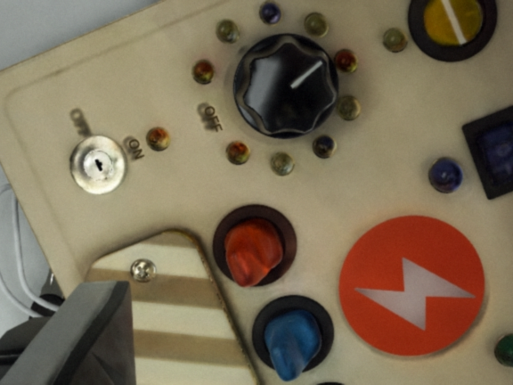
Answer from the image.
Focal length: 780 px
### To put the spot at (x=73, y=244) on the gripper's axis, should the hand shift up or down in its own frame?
For pointing at the spot at (x=73, y=244), the required vertical shift in the gripper's own frame is down.

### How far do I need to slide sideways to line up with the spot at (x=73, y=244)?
The sideways correction needed to align the end effector with the spot at (x=73, y=244) is 6.1 cm left.

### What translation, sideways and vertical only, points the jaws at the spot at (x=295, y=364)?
The alignment correction needed for the spot at (x=295, y=364) in the gripper frame is 0.1 cm left and 4.1 cm down.

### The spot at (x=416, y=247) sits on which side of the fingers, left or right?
The lateral correction needed for the spot at (x=416, y=247) is to the right.

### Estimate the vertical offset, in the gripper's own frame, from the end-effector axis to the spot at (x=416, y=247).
The up/down move of the end effector in its own frame that lines it up with the spot at (x=416, y=247) is 1.4 cm down.

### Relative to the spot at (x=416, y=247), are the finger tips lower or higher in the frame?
The finger tips are lower in the frame.

